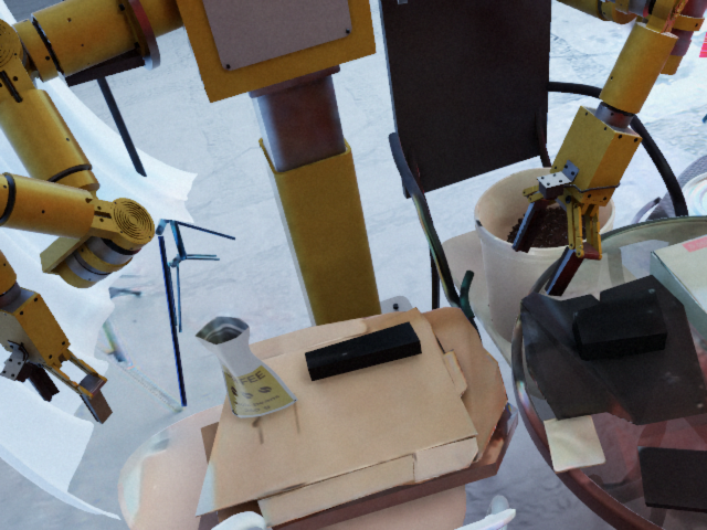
<question>Tell me the distance from the viewpoint to the point at 695,352. Round it. Spell it out.</question>
<answer>Ninety-one centimetres.</answer>
<question>Which lies at the greater depth: the point at 302,129 or the open pouch at 256,388?</question>
<answer>The point at 302,129.</answer>
<question>is the small flat cream square at 581,443 further away than 50 centimetres from cam
Return a boolean.</question>
<answer>True</answer>
<question>is the point at 440,390 further away than 300 centimetres from cam
Return a boolean.</question>
<answer>False</answer>
<question>How far apart, point to point, are the open pouch at 256,388 and the small flat cream square at 581,443? Round it. Spell it out.</question>
<answer>Forty-eight centimetres.</answer>
